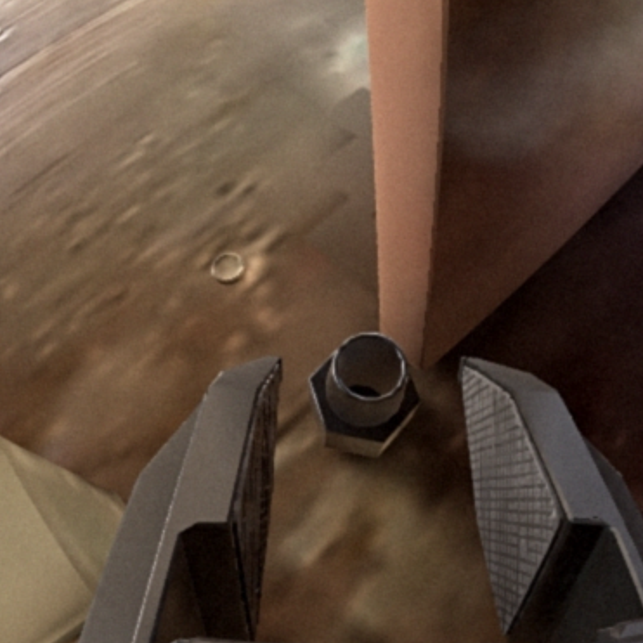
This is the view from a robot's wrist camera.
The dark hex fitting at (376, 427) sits 11.6 cm from the camera.
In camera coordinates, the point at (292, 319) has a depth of 14.5 cm.
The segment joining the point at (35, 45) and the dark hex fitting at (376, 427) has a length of 21.3 cm.
